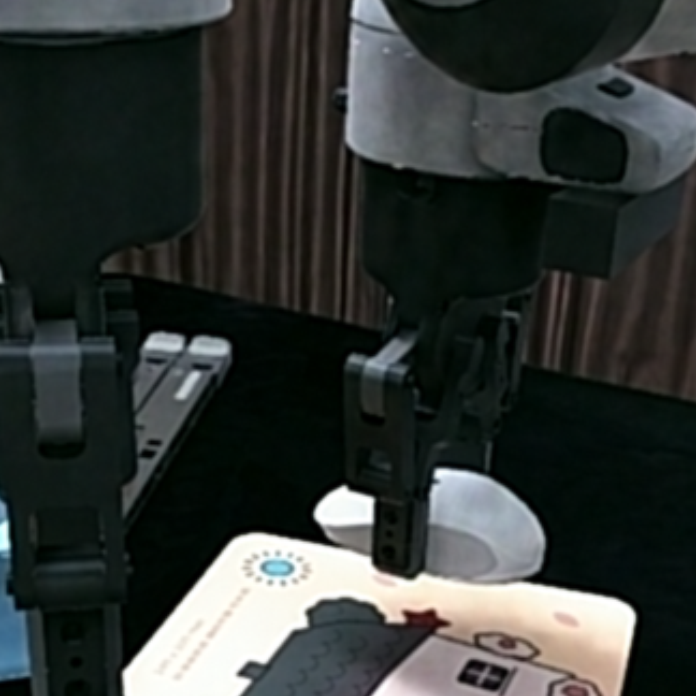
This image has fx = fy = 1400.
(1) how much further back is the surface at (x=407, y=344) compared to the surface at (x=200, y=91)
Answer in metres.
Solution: 0.201 m
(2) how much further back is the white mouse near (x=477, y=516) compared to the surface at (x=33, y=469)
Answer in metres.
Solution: 0.283 m
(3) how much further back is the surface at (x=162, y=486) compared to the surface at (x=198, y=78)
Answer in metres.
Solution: 0.440 m
